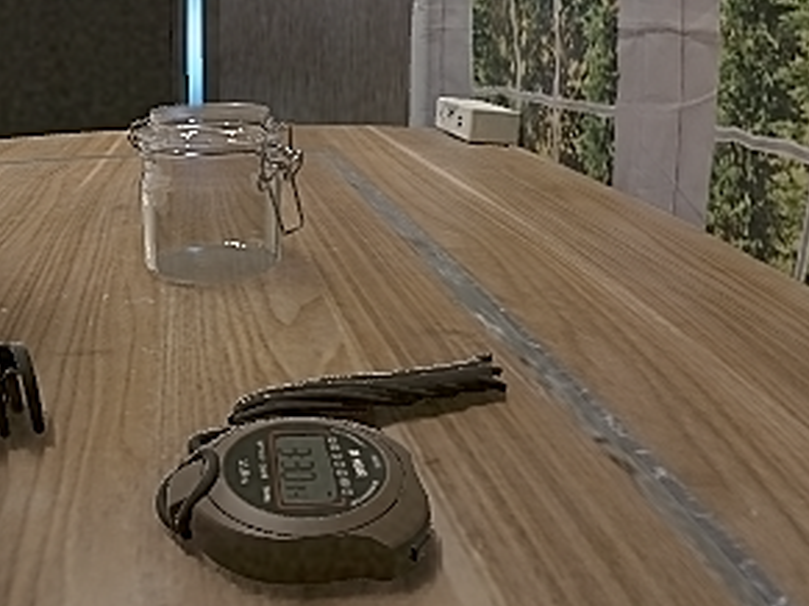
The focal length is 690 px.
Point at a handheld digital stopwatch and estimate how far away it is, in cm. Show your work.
Pixel: (307, 487)
Endpoints: (200, 501), (428, 501)
Apparent size = 428 - 200 = 228 px
Physical size ≈ 6.0 cm
Depth = focal length × physical size / apparent size = 690 × 6.0 / 228 = 18.2 cm
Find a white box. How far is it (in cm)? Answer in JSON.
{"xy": [487, 129], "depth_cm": 83.7}
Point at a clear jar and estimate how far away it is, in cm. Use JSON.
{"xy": [218, 190], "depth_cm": 33.8}
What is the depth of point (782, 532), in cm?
18.1
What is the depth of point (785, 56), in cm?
39.4
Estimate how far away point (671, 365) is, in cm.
28.8
